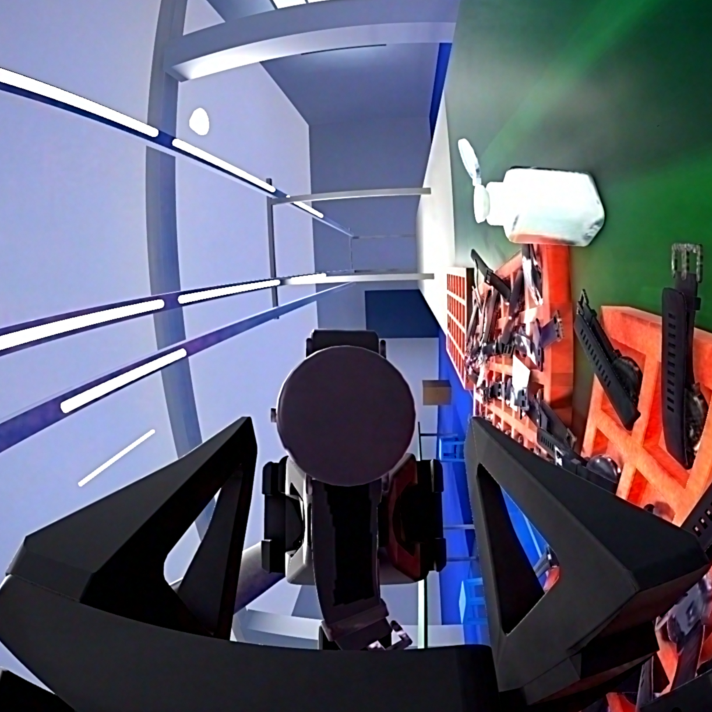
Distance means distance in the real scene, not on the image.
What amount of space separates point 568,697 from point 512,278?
21.30 inches

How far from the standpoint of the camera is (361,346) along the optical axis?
0.129m

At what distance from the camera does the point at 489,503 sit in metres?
0.097

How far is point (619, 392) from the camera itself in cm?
22.6

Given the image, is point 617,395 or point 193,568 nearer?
point 193,568

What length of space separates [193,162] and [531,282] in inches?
60.86

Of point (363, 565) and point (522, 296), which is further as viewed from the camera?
point (522, 296)

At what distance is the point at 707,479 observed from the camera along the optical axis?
0.434ft

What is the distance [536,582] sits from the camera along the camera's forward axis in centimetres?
8.2

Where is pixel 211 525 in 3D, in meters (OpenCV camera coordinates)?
(-0.039, 0.046, 0.093)

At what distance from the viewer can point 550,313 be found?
15.07 inches

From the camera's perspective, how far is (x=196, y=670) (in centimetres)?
3.1

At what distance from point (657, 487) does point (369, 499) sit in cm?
19.2

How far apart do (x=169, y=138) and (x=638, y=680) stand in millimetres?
1719

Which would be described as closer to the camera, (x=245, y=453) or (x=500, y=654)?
(x=500, y=654)

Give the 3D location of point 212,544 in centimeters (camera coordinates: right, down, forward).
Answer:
(-3.8, 5.0, 9.0)

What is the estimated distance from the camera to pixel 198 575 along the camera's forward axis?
8.4cm
